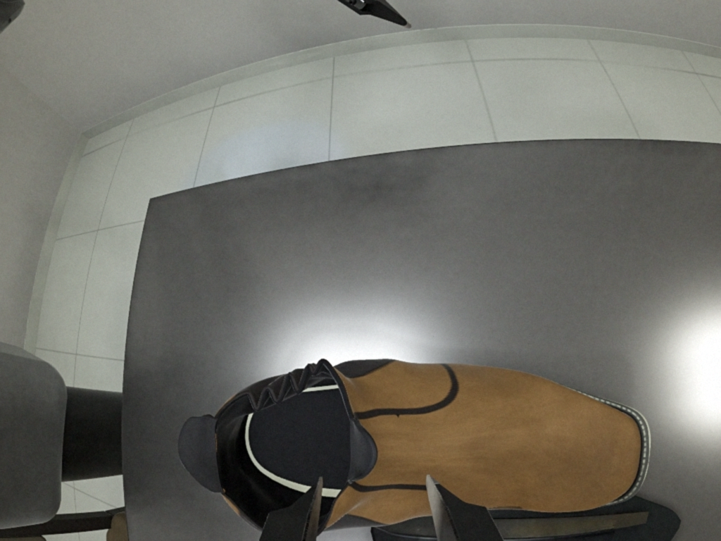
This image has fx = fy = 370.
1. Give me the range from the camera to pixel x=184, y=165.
1.483 m
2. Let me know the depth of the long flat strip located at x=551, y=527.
0.211 m
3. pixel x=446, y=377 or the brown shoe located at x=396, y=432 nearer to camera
the brown shoe located at x=396, y=432
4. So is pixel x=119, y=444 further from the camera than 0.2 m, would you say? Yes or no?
yes
